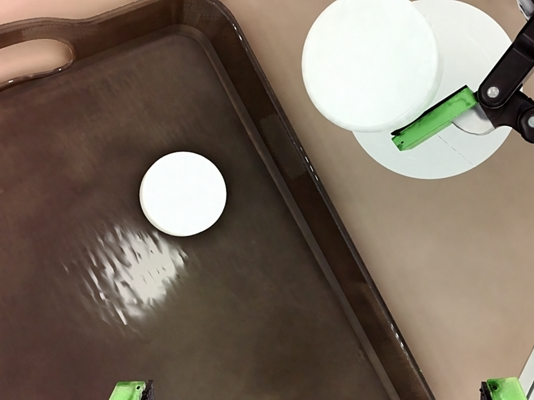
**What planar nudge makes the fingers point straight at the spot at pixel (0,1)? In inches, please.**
left by 7.8 inches, then up by 3.1 inches

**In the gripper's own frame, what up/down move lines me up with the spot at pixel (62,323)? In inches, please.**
down by 3.9 inches

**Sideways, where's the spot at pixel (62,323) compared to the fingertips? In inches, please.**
left by 6.0 inches

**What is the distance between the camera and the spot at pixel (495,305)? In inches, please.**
20.1 inches

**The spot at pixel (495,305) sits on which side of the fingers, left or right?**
right

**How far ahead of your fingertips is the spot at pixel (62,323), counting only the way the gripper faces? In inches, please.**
7.7 inches

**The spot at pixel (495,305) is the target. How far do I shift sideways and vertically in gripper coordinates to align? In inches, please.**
right by 5.5 inches, then down by 6.1 inches

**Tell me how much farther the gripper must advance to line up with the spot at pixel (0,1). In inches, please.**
11.0 inches

